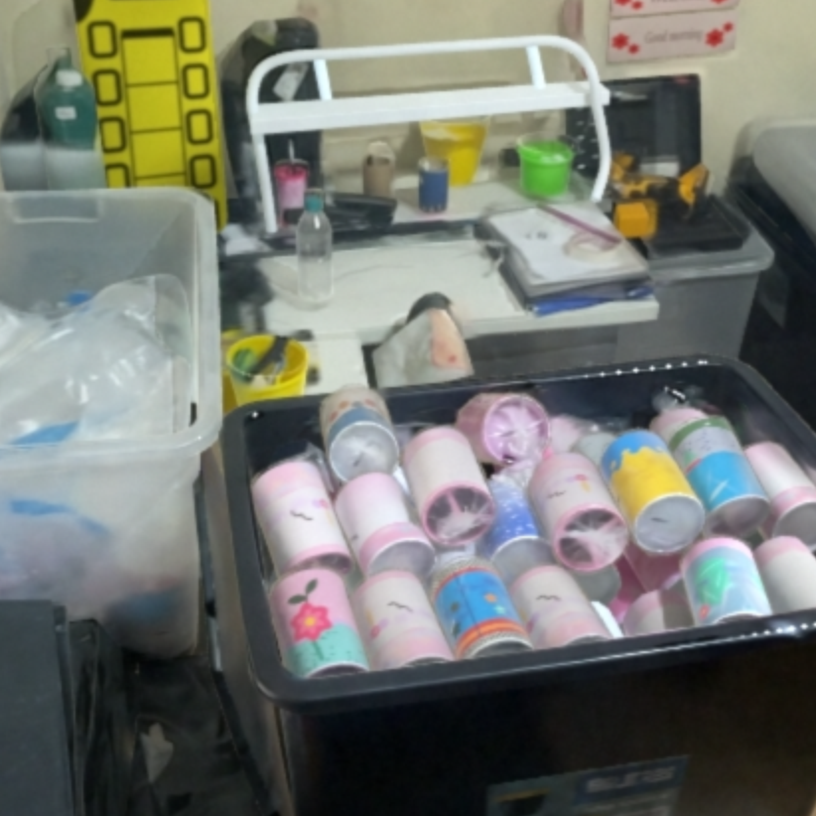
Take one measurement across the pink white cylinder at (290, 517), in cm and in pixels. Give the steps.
Actual size ~ 7.1 cm
Edge pixels: (260, 526), (333, 505)
Size in the image = sqrt((333 - 260)**2 + (526 - 505)**2) = 76 px
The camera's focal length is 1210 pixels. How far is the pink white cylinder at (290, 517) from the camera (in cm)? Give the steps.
Distance = focal length * actual size / size in the image = 1210 * 7.1 / 76 = 113.0 cm
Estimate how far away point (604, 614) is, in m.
1.12
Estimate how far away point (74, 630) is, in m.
1.32
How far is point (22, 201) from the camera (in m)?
1.62
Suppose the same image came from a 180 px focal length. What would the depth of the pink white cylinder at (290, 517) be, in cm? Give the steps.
Distance = focal length * actual size / size in the image = 180 * 7.1 / 76 = 16.8 cm
